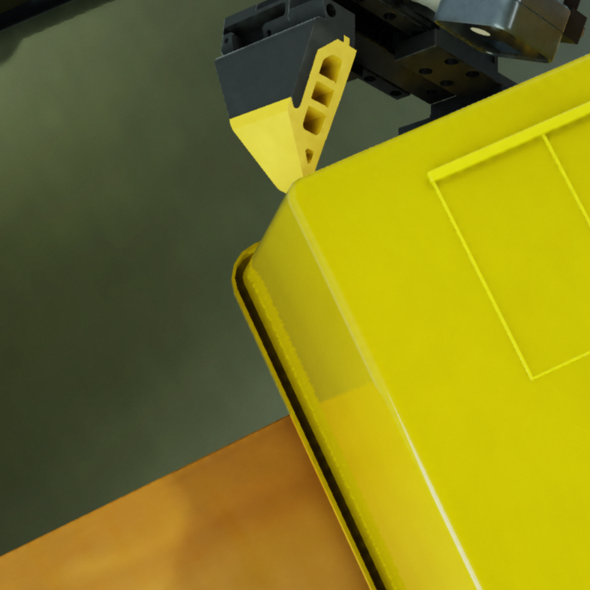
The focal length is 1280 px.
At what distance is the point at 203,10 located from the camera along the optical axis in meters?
1.728

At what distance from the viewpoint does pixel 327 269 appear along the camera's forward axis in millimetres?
436

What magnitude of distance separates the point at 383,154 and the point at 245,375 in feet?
3.679

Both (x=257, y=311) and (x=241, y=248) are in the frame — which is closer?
(x=257, y=311)

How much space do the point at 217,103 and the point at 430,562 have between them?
1.279 meters

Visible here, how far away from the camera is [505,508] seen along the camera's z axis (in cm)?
41.9

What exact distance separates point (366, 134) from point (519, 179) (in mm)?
1225

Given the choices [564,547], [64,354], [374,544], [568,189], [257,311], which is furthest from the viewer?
[64,354]

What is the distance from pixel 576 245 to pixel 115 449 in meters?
1.149

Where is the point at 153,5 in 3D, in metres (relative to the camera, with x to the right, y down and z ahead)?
(-0.191, -0.390, 1.733)

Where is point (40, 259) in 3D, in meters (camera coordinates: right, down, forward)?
(-0.319, -0.045, 1.613)

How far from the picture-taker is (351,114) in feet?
5.475

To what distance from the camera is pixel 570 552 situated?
0.417 meters

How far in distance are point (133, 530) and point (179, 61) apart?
1.193m

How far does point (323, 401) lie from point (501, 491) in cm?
11.7

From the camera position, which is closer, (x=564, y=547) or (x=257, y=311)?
(x=564, y=547)

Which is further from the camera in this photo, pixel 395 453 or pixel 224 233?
pixel 224 233

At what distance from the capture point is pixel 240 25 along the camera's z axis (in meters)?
0.563

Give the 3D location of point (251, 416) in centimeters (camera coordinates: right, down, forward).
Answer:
(-5.2, 14.6, 153.6)

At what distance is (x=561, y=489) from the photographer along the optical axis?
42.1 cm

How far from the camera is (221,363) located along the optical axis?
1560 millimetres

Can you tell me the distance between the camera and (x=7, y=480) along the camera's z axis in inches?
59.80

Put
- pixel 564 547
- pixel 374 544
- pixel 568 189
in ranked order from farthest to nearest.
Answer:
pixel 374 544
pixel 568 189
pixel 564 547
